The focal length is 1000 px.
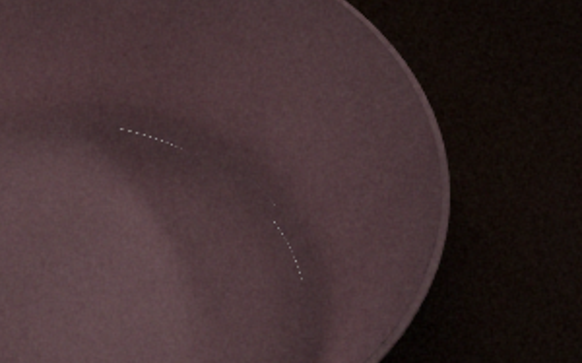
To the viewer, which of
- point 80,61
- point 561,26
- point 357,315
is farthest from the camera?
point 561,26

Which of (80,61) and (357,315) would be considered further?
(80,61)

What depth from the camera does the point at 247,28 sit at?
0.205 m

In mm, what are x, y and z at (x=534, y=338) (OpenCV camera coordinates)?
(50, 32, 209)

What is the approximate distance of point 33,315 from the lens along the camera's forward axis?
0.191m

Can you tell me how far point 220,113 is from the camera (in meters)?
0.217

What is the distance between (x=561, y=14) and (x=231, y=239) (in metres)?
0.129

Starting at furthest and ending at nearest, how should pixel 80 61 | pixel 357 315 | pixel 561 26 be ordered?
pixel 561 26 > pixel 80 61 > pixel 357 315

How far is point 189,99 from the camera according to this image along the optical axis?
21.8 centimetres

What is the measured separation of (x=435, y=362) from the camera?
0.663 ft

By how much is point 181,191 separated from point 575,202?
92mm

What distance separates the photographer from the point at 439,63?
0.262 m

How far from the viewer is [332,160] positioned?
7.84 inches

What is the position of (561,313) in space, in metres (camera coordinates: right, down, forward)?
(0.057, 0.028, 0.215)

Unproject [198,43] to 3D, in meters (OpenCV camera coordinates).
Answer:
(-0.019, -0.029, 0.211)

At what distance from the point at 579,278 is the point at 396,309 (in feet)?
0.271

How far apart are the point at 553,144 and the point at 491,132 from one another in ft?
0.051

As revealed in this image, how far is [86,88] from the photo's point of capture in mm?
218

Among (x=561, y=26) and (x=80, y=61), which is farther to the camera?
(x=561, y=26)

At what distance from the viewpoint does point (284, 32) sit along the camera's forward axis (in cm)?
20.1

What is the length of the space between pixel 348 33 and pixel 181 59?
1.63 inches

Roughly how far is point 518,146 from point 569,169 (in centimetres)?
1.3
